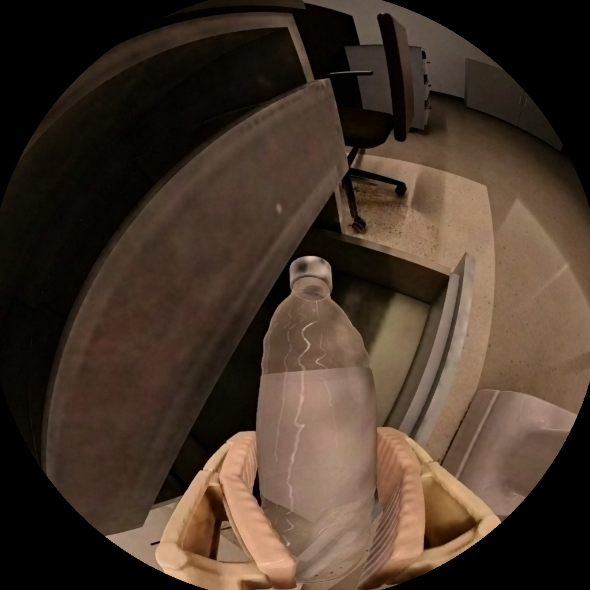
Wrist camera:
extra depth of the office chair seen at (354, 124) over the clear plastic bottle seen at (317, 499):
55 cm
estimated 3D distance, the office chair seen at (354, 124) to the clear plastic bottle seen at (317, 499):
96 cm
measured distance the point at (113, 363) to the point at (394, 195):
131 cm
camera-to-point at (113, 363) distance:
8 cm
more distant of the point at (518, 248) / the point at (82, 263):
the point at (518, 248)
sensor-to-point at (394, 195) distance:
103 cm
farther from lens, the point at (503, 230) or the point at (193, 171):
the point at (503, 230)
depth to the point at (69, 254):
32 cm
